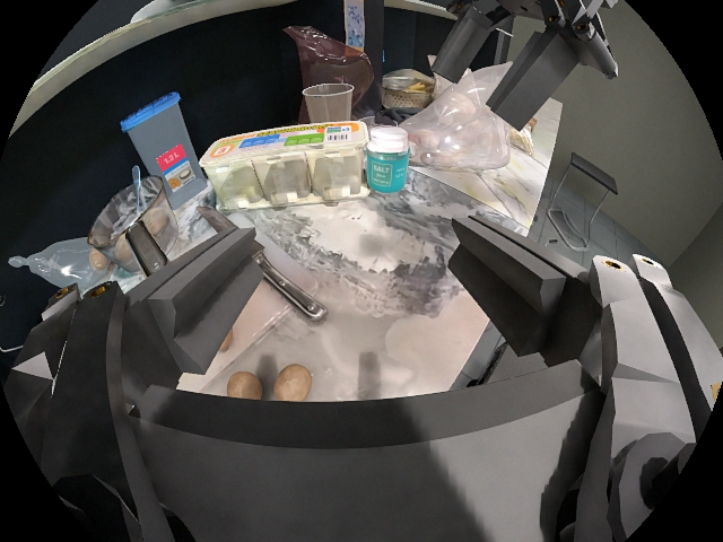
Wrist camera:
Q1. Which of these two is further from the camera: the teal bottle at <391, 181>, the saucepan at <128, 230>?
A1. the teal bottle

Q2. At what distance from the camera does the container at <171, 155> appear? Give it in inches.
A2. 12.6 inches

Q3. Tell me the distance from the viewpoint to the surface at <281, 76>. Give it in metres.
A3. 0.474 metres

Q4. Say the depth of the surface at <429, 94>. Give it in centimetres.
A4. 52.1 centimetres

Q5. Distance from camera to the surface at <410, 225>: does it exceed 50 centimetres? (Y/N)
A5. N

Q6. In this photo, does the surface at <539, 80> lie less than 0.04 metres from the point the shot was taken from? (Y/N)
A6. N

